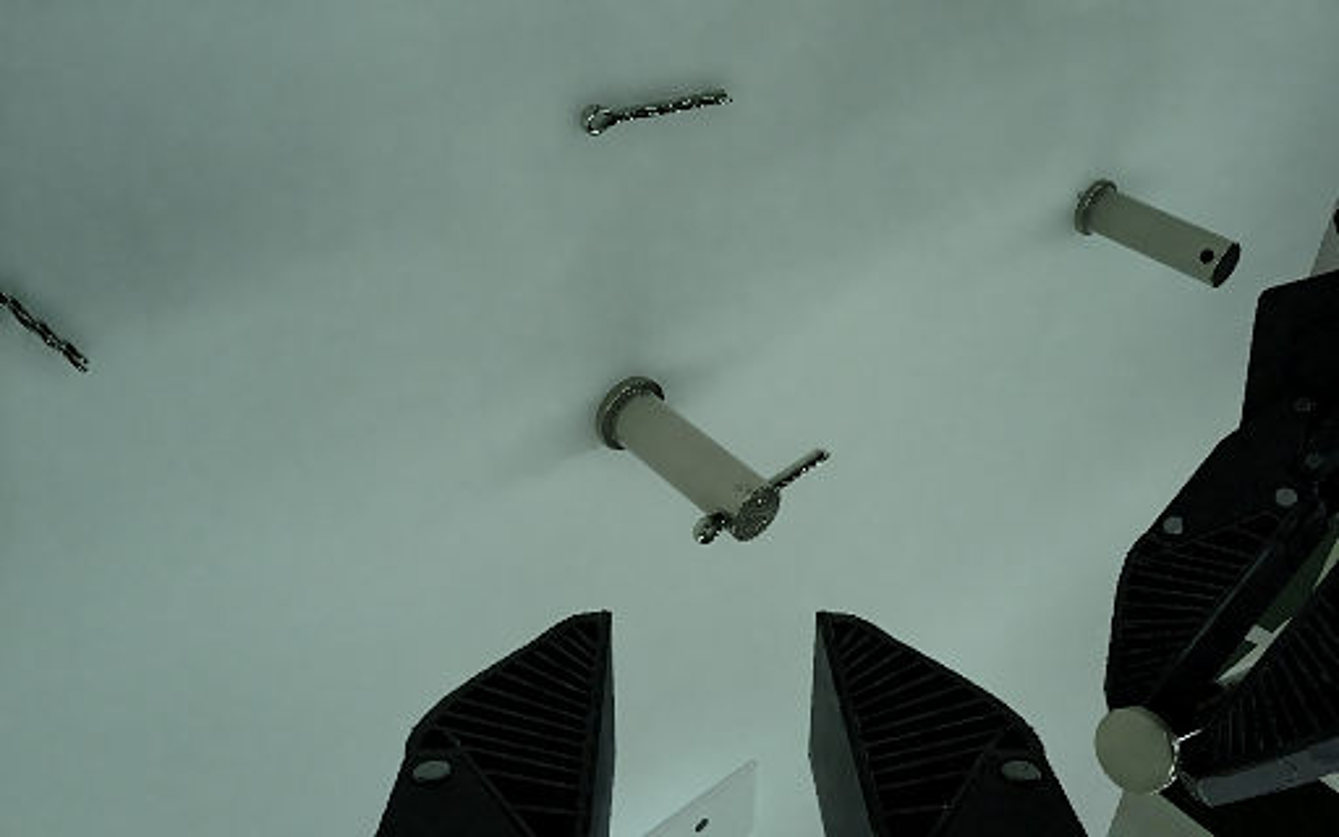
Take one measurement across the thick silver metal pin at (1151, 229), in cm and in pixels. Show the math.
True size ≈ 6.8 cm
Opposite edges: (1080, 200), (1236, 264)
Apparent size = √((1236 - 1080)² + (264 - 200)²) = 169 px
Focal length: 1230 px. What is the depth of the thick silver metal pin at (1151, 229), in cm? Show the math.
Distance = focal length × true size / apparent size = 1230 × 6.8 / 169 = 49.5 cm
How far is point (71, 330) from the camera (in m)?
0.272
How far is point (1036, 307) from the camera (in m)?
0.550
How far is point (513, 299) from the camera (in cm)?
35.0
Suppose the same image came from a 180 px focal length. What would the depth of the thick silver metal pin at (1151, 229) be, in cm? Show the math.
Distance = focal length × true size / apparent size = 180 × 6.8 / 169 = 7.2 cm
